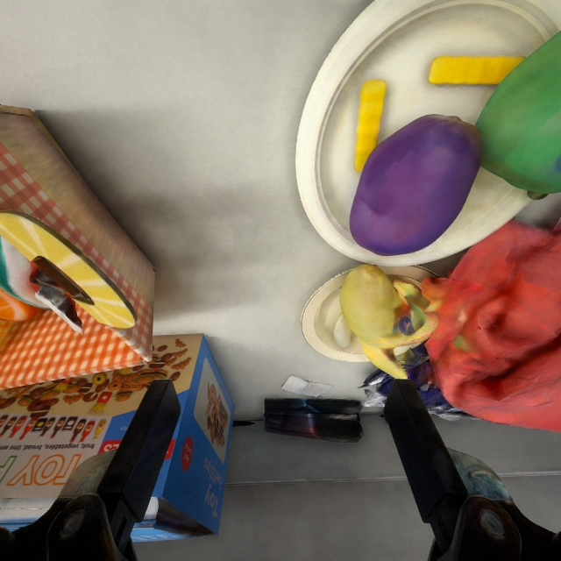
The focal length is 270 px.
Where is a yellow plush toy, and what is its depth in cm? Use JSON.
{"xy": [376, 318], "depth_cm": 22.1}
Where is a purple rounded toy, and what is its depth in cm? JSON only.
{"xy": [429, 147], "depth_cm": 14.2}
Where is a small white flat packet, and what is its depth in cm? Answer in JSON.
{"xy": [292, 380], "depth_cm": 40.4}
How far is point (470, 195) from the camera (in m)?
0.214
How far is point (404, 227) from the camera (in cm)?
15.9
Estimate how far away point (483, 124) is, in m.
0.142
